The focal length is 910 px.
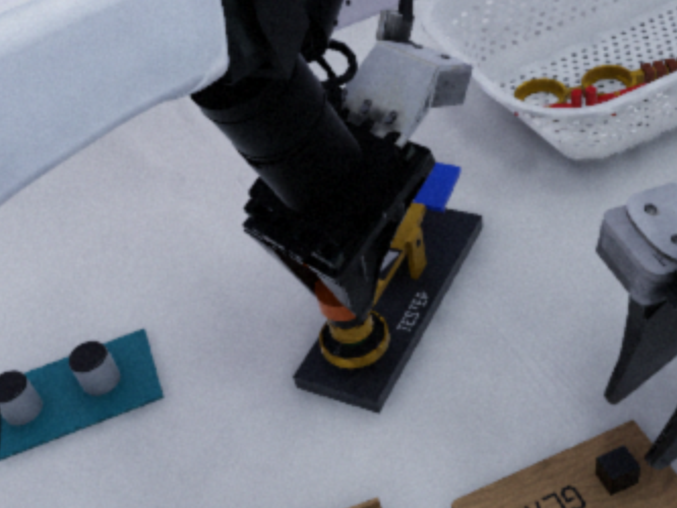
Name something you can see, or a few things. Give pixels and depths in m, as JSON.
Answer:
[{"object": "sliding lid", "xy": [614, 496], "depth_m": 0.553}]

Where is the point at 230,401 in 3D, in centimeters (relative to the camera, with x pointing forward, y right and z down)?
(66.7, -7.9, 10.9)

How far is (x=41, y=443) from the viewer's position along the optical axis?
666mm

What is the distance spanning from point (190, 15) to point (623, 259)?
0.211 meters

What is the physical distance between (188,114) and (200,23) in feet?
1.943

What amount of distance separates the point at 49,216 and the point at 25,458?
0.915 feet

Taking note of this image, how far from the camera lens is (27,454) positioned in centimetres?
66.4

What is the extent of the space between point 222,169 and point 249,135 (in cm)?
40.5

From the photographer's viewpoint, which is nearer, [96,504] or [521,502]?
[521,502]

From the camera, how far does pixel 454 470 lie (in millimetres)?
592

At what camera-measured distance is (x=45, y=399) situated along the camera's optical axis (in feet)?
2.277

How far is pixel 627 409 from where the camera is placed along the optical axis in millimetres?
602

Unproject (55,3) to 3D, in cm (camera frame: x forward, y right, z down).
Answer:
(31.2, -9.4, -8.3)

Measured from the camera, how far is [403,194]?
0.543 meters

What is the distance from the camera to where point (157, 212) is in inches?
33.16

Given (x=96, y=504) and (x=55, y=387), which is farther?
(x=55, y=387)

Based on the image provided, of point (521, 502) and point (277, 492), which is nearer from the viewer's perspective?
point (521, 502)

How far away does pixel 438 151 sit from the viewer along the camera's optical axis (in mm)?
835
